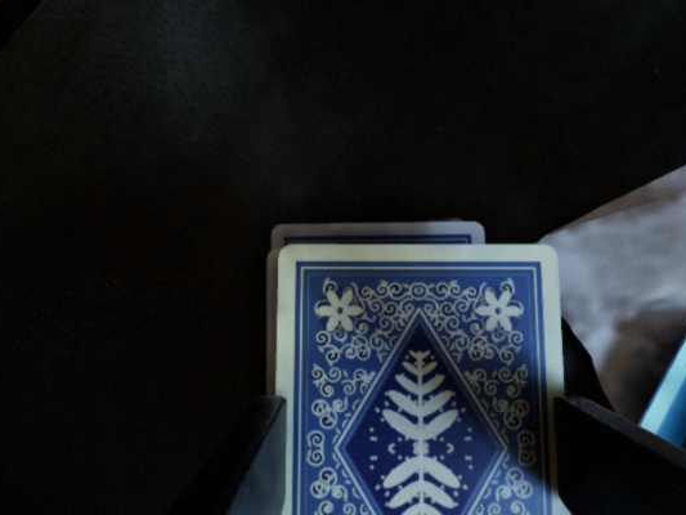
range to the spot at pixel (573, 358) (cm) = 8.0
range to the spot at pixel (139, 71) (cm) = 9.6
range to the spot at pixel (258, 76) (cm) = 9.3
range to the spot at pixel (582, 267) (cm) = 7.9
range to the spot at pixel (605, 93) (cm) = 8.5
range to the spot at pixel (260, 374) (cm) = 8.6
